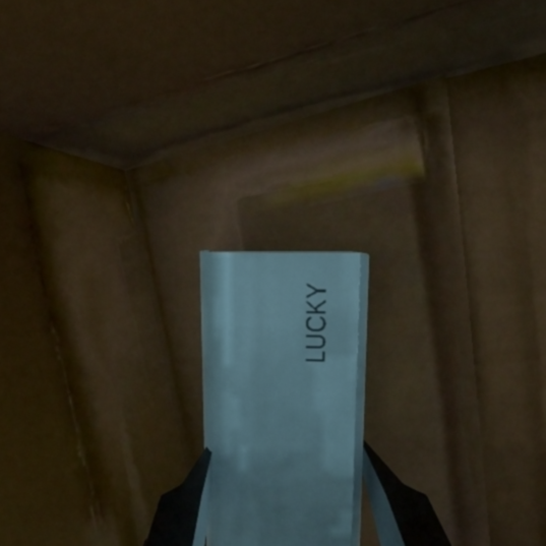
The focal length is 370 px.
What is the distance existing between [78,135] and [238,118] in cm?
5.8

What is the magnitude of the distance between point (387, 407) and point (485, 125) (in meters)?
0.11

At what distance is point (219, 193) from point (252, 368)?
84mm

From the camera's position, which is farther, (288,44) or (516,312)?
(516,312)

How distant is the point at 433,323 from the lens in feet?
0.47

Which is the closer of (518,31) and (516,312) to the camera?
(518,31)

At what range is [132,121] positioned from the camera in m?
0.13

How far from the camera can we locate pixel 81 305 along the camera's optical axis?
0.14 meters

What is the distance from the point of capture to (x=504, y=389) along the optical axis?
14.3 centimetres

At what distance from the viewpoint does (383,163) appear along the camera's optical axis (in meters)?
0.14

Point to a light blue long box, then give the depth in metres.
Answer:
[308, 492], 0.126 metres

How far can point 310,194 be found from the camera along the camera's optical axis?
0.15m

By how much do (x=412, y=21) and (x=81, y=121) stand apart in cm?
10.3

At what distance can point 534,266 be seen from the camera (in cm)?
13.6

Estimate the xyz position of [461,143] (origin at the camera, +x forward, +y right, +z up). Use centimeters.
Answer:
(13.8, 6.9, 4.7)

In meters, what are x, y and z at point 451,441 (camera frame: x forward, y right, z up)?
(0.147, 0.071, -0.067)

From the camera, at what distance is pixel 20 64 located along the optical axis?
8.7 centimetres

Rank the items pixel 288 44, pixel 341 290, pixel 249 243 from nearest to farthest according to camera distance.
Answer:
pixel 288 44, pixel 341 290, pixel 249 243
